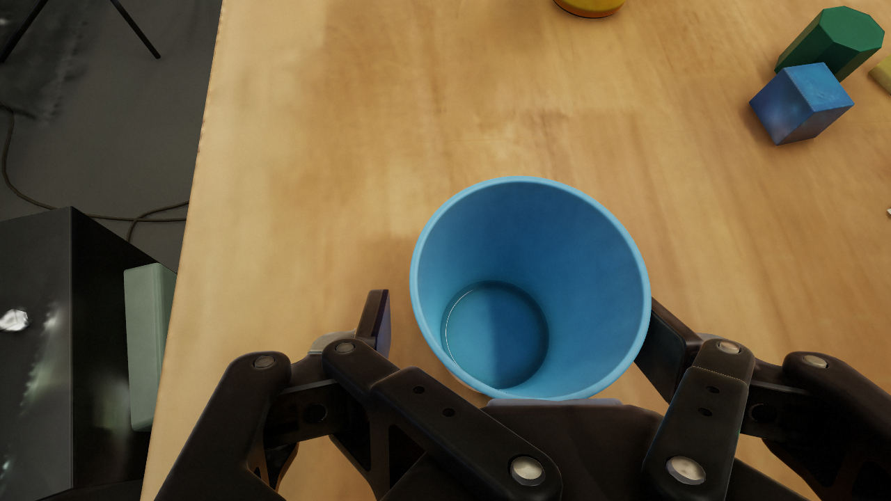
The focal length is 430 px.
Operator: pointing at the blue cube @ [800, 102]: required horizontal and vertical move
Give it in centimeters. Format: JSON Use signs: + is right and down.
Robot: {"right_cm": 18.8, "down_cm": -7.3}
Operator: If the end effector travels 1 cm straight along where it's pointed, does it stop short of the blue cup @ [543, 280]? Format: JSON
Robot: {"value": true}
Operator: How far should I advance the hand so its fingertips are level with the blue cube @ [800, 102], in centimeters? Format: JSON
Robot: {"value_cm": 10.4}
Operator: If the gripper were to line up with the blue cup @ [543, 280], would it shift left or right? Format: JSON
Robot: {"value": "right"}
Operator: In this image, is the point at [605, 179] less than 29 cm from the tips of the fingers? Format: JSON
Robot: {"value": true}
